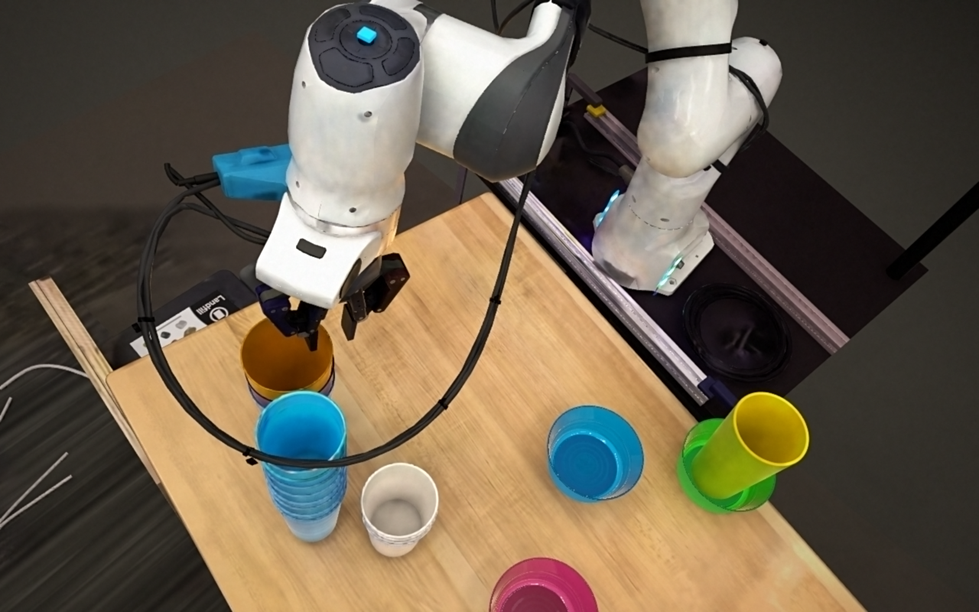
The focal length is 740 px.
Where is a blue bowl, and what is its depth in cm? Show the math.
Pixel: (604, 460)
Opposite edges: (595, 405), (595, 502)
Apparent size = 502 - 405 = 97 px
Real size: about 12.1 cm
Depth = focal length * real size / apparent size = 740 * 12.1 / 97 = 92.3 cm
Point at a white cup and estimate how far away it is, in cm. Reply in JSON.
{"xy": [393, 498], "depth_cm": 83.3}
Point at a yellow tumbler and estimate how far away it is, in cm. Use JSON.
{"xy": [768, 415], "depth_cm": 87.0}
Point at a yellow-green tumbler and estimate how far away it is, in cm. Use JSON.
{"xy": [717, 463], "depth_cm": 86.7}
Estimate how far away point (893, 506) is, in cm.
204.6
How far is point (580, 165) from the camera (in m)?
1.355
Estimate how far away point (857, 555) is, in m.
1.952
